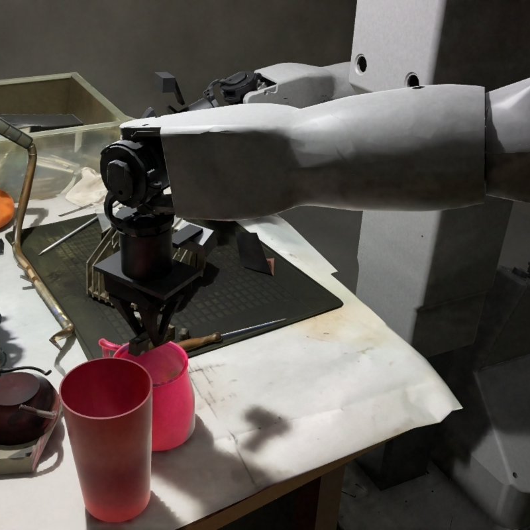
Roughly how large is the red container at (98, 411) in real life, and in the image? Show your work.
Real size ~ 17.8 cm
Opposite edges: (105, 357), (105, 521)
Apparent size = 521 - 357 = 164 px
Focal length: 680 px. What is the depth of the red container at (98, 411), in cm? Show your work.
Depth = focal length * real size / apparent size = 680 * 17.8 / 164 = 73.8 cm
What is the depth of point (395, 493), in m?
1.390
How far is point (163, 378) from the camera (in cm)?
90.6
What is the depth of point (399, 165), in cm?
54.6
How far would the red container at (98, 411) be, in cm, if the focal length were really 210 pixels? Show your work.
Depth = focal length * real size / apparent size = 210 * 17.8 / 164 = 22.8 cm
